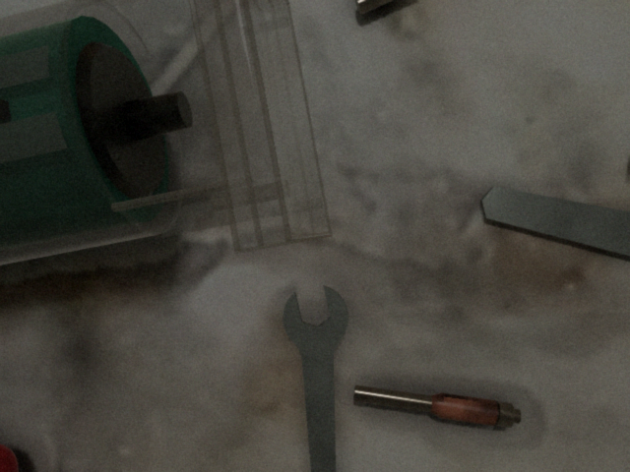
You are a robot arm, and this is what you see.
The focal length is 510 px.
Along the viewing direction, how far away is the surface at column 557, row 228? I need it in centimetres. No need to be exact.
Relative to the camera, the surface at column 557, row 228 sits at a depth of 19 centimetres.
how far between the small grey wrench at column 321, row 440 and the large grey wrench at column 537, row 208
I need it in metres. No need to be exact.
A straight line from the small grey wrench at column 321, row 440 to the large grey wrench at column 537, row 208 would be 0.12 metres long.
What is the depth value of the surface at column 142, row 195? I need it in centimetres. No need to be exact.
The surface at column 142, row 195 lies at roughly 16 centimetres from the camera.
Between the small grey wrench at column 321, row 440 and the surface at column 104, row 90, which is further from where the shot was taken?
Given the surface at column 104, row 90 and the small grey wrench at column 321, row 440, the farther one from the lens is the small grey wrench at column 321, row 440.
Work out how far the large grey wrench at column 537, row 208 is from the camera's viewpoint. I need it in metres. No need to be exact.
From where the picture was taken, the large grey wrench at column 537, row 208 is about 0.19 metres away.
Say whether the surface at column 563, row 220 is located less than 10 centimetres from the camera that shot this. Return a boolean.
False
